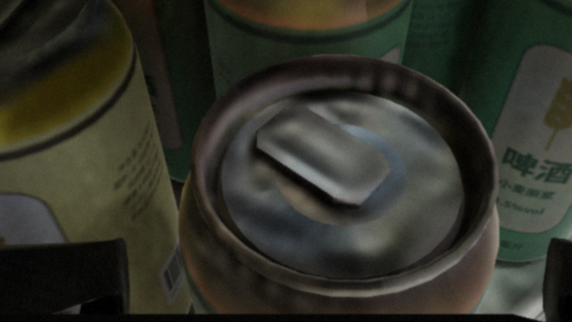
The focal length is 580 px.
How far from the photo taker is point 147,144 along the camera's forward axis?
0.17 meters

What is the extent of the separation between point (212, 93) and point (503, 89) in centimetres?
11.4

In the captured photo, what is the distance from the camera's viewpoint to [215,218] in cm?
9.6

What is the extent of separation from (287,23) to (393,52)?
3.9 cm

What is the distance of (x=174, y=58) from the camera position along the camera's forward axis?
226 millimetres

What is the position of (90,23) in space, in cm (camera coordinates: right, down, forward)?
(-4.6, -3.2, 13.7)

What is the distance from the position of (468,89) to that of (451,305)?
141mm

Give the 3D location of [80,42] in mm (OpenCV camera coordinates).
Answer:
(-47, -27, 134)

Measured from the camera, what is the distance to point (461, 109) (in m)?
0.11

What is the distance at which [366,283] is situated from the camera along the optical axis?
0.289ft

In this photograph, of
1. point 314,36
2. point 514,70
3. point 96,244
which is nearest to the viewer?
point 96,244

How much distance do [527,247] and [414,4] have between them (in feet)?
0.38

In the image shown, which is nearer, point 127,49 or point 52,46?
point 52,46

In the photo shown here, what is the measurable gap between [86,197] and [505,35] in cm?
13.9

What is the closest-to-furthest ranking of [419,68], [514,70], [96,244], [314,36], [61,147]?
[96,244], [61,147], [314,36], [514,70], [419,68]

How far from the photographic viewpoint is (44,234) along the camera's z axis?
0.16m

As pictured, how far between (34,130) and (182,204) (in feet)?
0.14

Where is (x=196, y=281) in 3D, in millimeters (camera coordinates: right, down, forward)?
(-17, 22, 107)

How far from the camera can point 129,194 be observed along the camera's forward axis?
166 mm

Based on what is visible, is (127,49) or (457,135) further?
(127,49)

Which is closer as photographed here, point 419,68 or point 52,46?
point 52,46

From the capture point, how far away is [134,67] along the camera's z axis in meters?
0.15

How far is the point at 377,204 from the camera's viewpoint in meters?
0.10
